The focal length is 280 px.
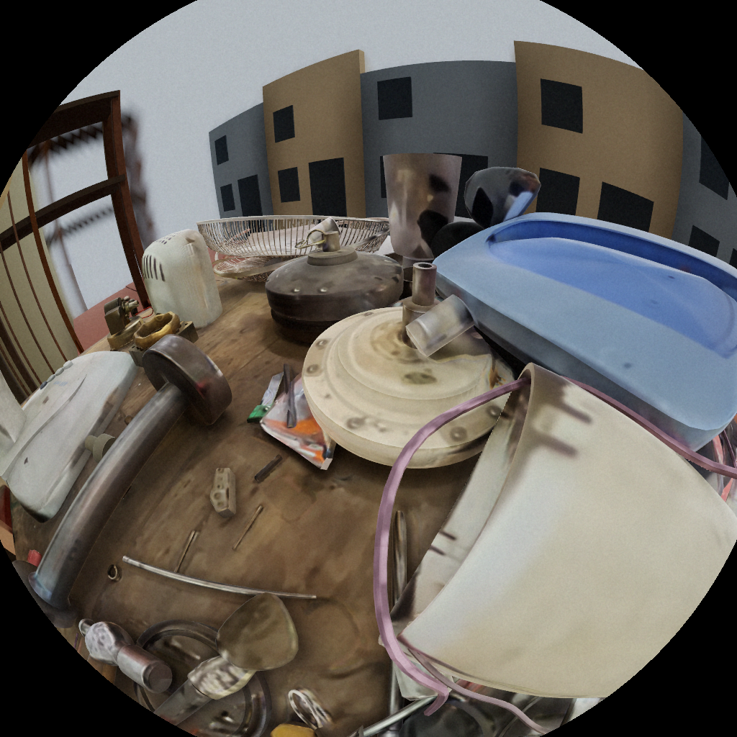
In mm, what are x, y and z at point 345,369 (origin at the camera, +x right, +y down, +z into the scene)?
(-15, 1, 188)

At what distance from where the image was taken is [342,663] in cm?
8.5

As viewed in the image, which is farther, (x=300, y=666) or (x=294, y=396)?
(x=294, y=396)

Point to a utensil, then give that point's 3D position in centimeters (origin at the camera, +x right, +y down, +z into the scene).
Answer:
(253, 635), at (-5.1, 11.9, 7.6)

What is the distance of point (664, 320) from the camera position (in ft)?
0.271

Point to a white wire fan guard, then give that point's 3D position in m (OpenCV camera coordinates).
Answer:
(215, 247), at (-0.264, -0.208, 0.403)

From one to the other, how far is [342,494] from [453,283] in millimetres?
164

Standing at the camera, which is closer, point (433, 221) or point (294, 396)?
point (294, 396)

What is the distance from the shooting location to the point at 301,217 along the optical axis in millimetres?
343

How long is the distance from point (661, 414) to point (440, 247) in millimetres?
333

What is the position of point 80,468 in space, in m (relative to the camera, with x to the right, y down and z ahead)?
(-0.291, 0.101, 0.162)

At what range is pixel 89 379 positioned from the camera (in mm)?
214

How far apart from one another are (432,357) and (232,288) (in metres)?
0.453

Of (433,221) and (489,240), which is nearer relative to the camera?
(489,240)

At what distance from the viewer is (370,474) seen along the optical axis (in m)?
0.182

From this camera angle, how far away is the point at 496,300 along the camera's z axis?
5.80 inches

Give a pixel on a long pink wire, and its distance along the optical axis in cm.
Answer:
(426, 430), 8.2 cm

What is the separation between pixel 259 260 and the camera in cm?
63.6

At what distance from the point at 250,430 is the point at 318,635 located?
0.538 ft

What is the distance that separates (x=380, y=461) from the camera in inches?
6.46
